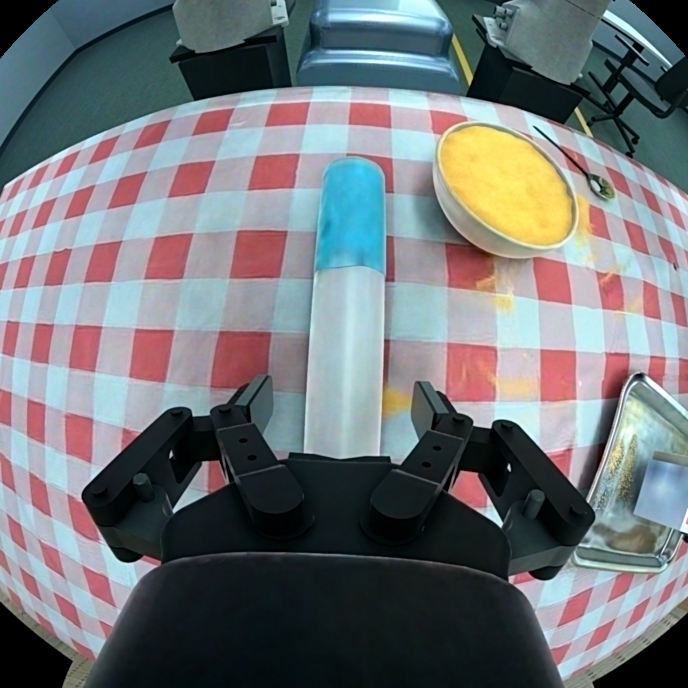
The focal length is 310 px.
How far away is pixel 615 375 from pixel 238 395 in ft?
0.996

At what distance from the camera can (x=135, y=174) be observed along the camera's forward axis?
0.764ft

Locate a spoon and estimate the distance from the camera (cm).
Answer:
[605,192], 23.0 cm

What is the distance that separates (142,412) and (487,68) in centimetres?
68.8

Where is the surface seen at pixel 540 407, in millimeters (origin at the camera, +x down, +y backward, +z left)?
(48, -197, -149)

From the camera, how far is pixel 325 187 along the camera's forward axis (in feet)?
0.612

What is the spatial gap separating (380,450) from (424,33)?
54.1cm

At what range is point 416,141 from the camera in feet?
0.768

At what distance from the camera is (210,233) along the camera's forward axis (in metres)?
0.220

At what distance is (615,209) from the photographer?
0.231 m

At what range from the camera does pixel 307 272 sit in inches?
8.37

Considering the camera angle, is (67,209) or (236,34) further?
(236,34)

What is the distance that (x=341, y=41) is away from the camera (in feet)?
0.990

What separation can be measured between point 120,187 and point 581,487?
1.707ft

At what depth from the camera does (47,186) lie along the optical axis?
0.240 meters

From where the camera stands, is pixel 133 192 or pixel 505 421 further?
pixel 133 192

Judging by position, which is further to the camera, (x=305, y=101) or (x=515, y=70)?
(x=515, y=70)

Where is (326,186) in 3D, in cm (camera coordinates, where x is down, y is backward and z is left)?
(-10.5, -18.6, 1.2)

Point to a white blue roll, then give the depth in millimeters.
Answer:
(343, 416), 154 millimeters
